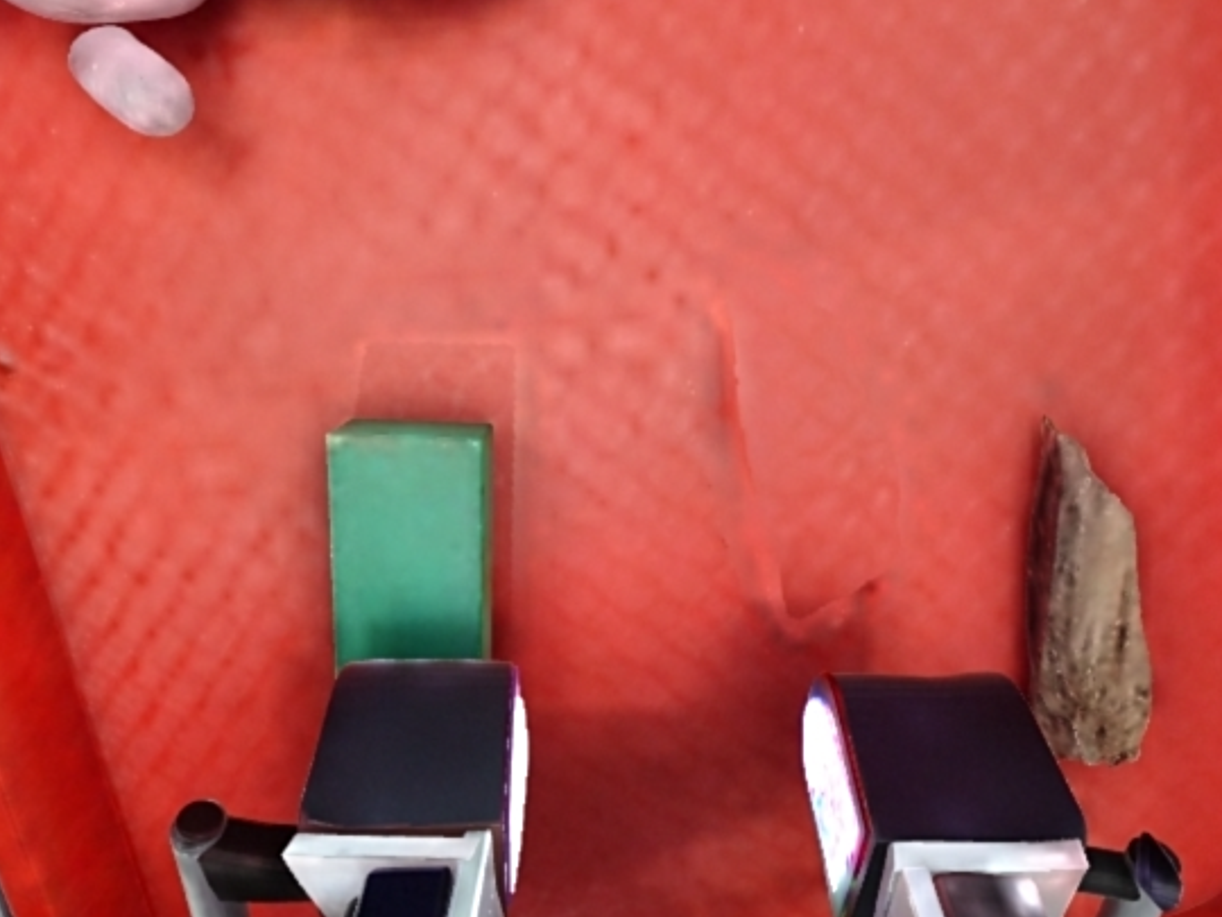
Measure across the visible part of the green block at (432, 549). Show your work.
Actual size: about 3.0 cm
Edge pixels: (330, 549), (492, 549)
Size in the image = 492 - 330 = 162 px
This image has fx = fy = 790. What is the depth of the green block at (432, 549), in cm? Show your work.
Depth = focal length * actual size / size in the image = 790 * 3.0 / 162 = 14.6 cm
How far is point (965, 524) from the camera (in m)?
0.162
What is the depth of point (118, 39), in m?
0.116
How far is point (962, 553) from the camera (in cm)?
16.3
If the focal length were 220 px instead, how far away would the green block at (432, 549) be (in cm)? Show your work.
Depth = focal length * actual size / size in the image = 220 * 3.0 / 162 = 4.1 cm
